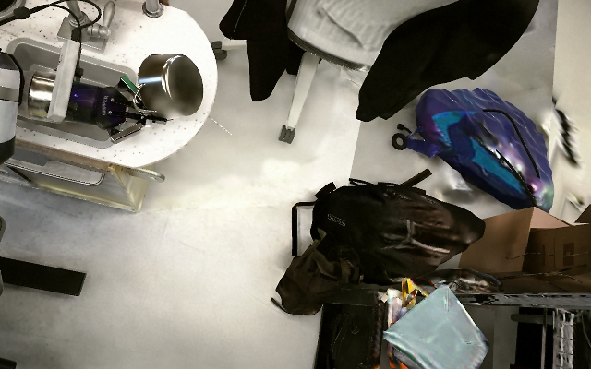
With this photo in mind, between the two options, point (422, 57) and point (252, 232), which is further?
point (252, 232)

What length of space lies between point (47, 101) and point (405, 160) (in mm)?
1278

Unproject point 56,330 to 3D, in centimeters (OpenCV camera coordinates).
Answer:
(-69.9, 42.9, 129.0)

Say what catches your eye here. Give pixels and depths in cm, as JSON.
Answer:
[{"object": "tap lever", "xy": [108, 7], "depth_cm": 89.6}, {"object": "backpack", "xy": [390, 231], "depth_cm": 120.0}, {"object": "silver pot", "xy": [180, 87], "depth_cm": 82.6}, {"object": "blue bag", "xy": [515, 170], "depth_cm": 161.6}]

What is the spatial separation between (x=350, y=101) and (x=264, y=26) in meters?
0.682

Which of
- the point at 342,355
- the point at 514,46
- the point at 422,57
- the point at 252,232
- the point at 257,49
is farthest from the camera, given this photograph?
the point at 514,46

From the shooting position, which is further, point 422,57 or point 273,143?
point 273,143

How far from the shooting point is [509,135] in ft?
5.577

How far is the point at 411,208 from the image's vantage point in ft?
3.839

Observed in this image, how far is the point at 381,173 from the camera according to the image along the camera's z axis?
166.8 centimetres

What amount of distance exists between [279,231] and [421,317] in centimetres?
64.8

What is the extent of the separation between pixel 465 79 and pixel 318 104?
68.2cm

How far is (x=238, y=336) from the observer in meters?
1.410

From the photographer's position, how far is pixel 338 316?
1411mm

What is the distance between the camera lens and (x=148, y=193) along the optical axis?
144.3 cm

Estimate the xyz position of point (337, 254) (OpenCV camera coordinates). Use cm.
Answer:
(12.4, 20.5, 129.6)

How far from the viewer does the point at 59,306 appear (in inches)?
51.43

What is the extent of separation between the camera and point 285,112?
1.630 metres
